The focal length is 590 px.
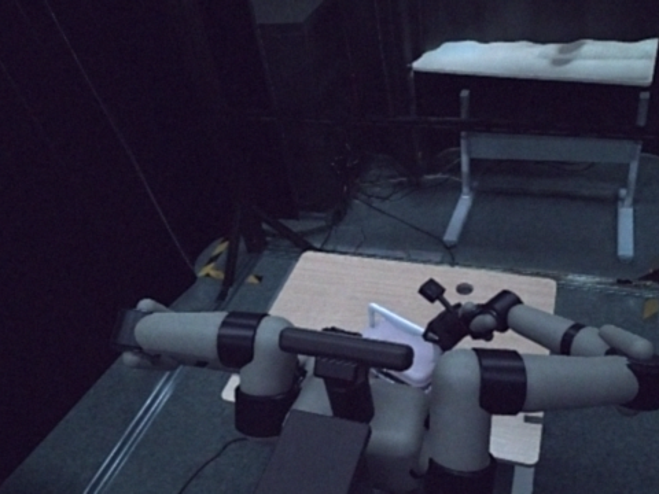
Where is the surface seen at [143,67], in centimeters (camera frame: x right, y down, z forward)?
(-77.8, -75.1, 251.5)

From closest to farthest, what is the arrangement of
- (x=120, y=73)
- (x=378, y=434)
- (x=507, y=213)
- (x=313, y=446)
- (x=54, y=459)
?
(x=313, y=446)
(x=378, y=434)
(x=54, y=459)
(x=120, y=73)
(x=507, y=213)

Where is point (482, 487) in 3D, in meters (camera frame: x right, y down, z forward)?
(0.201, 0.317, 0.772)

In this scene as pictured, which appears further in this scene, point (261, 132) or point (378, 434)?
point (261, 132)

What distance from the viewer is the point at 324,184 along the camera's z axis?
2983 millimetres

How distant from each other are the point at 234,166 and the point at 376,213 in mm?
834

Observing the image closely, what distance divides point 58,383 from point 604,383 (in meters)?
2.188

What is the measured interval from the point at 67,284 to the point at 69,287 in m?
0.014

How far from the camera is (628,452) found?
6.216 feet

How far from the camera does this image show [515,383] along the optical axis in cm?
74.9

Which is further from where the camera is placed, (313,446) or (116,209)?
(116,209)

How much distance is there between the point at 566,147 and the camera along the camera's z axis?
2.757 m

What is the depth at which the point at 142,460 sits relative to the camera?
86.07 inches

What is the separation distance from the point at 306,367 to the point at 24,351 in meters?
1.519

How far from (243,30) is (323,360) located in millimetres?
2112

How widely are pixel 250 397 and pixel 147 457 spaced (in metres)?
1.528

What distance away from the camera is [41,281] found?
2.298 m

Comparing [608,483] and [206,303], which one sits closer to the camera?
[608,483]

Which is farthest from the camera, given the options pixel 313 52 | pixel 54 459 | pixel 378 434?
pixel 313 52

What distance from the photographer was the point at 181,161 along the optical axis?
2824mm

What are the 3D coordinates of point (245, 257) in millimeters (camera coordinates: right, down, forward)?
(-424, 52, 3005)

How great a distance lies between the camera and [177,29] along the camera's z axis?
90.22 inches

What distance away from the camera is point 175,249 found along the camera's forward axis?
279.0 centimetres
